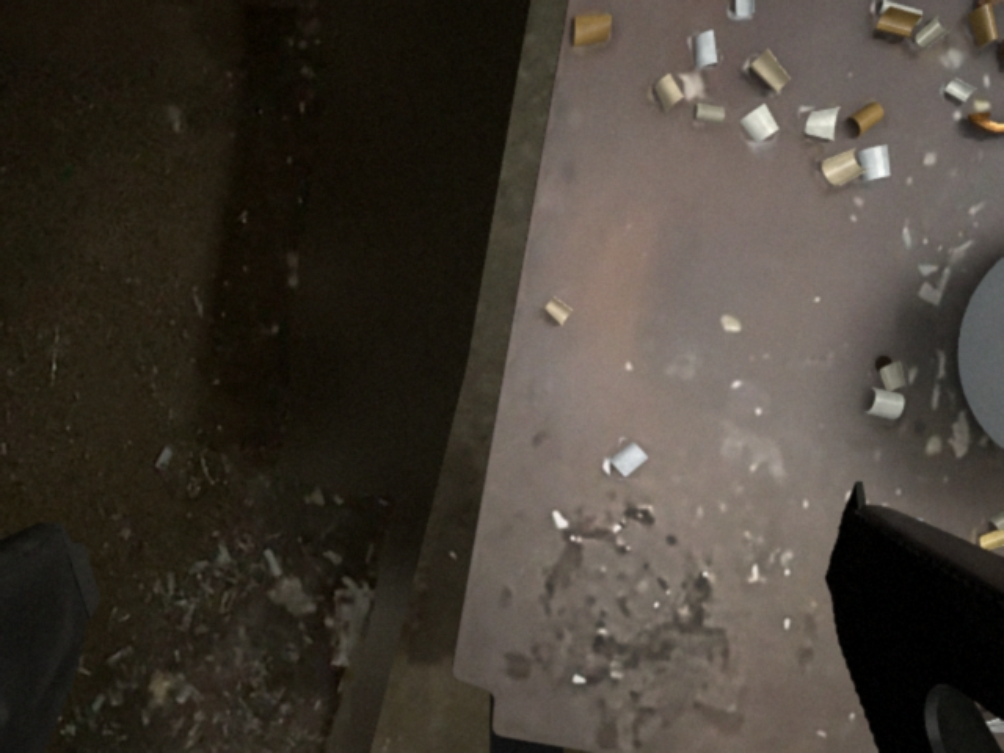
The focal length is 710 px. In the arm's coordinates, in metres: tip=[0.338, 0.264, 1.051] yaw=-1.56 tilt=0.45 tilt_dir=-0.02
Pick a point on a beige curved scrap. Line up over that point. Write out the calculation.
Beige curved scrap: at (846, 162)
Going straight down, the gripper lands at: (489, 366)
Error right in the picture ≈ 0.189 m
Error up in the picture ≈ 0.121 m
Picture right, in the arm's axes = (cos(yaw), sin(yaw)) = (cos(-1.56), sin(-1.56)) = (0.011, -1.000)
Picture up, in the arm's axes = (-sin(yaw), cos(yaw)) = (1.000, 0.011)
Move = error right * picture right + error up * picture up = 0.189 * (0.011, -1.000) + 0.121 * (1.000, 0.011) = (0.123, -0.188) m
New position = tip + move = (0.338, 0.264) + (0.123, -0.188) = (0.461, 0.076) m
Distance to move = sqrt(0.123^2 + (-0.188)^2) = 0.225 m
Lined up before the move (within 0.02 m)? 0.225 >= 0.02, so no
